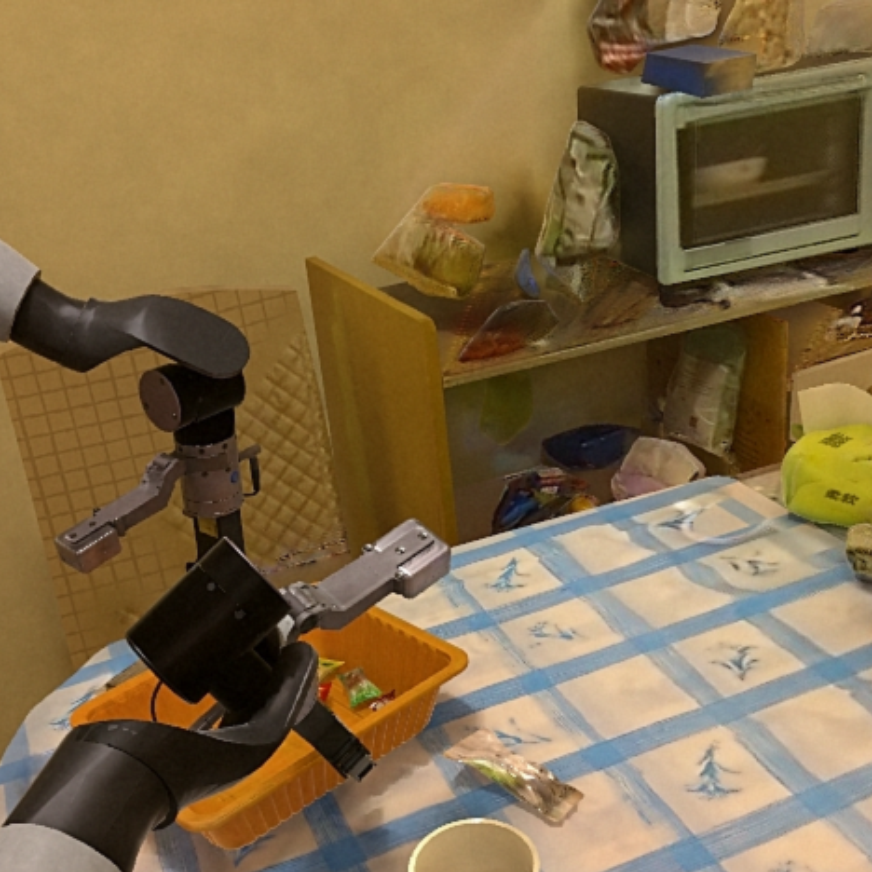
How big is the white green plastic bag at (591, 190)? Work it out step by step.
True span ≈ 25.3 cm
Edge pixels: (563, 284), (607, 137)
Span in the image = sqrt((607 - 563)^2 + (284 - 137)^2) = 153 px
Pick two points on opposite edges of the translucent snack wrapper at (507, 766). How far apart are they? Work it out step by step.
True span ≈ 10.4 cm
Edge pixels: (462, 740), (573, 806)
Span in the image = sqrt((573 - 462)^2 + (806 - 740)^2) = 129 px
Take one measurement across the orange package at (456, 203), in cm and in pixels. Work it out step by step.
True span ≈ 12.6 cm
Edge pixels: (418, 201), (495, 207)
Span in the image = sqrt((495 - 418)^2 + (207 - 201)^2) = 77 px
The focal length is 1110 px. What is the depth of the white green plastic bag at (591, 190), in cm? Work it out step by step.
Distance from the camera = focal length * true span / span in the image = 1110 * 25.3 / 153 = 183.5 cm
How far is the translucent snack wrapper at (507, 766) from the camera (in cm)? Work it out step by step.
Distance from the camera = focal length * true span / span in the image = 1110 * 10.4 / 129 = 89.5 cm
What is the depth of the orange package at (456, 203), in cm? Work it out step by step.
Distance from the camera = focal length * true span / span in the image = 1110 * 12.6 / 77 = 181.6 cm
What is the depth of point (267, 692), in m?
0.634
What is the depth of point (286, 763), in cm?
92.8
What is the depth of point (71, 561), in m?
0.944
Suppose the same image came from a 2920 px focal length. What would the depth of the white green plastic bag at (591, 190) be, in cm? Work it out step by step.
Distance from the camera = focal length * true span / span in the image = 2920 * 25.3 / 153 = 482.8 cm
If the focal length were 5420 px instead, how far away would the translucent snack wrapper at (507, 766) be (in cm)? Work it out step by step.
Distance from the camera = focal length * true span / span in the image = 5420 * 10.4 / 129 = 437.0 cm
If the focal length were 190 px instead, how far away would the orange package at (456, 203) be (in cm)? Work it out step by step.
Distance from the camera = focal length * true span / span in the image = 190 * 12.6 / 77 = 31.1 cm
